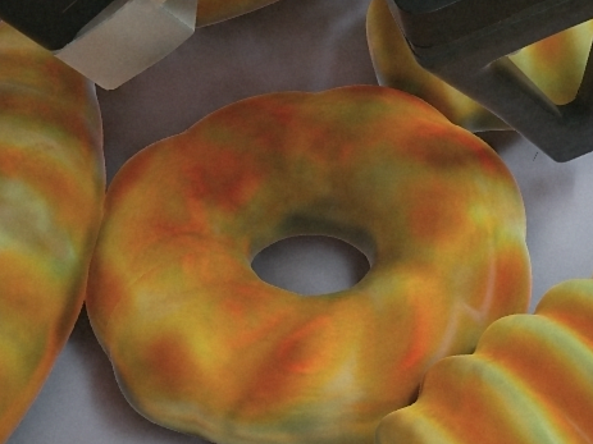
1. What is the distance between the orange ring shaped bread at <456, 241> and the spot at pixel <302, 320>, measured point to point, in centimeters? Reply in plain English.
From the orange ring shaped bread at <456, 241> to the spot at pixel <302, 320> it is 4.1 centimeters.
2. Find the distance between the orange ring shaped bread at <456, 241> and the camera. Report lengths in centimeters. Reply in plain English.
The image puts the orange ring shaped bread at <456, 241> at a depth of 50.3 centimeters.
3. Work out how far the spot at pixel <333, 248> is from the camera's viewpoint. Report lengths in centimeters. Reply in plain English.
The spot at pixel <333, 248> has a depth from the camera of 53.2 centimeters.
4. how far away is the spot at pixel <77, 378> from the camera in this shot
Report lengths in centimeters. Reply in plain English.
Relative to the camera, the spot at pixel <77, 378> sits at a depth of 51.1 centimeters.
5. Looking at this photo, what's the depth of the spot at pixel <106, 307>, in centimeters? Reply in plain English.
From where the picture was taken, the spot at pixel <106, 307> is about 50.5 centimeters away.
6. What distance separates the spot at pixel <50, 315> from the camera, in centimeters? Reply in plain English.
The image puts the spot at pixel <50, 315> at a depth of 49.8 centimeters.
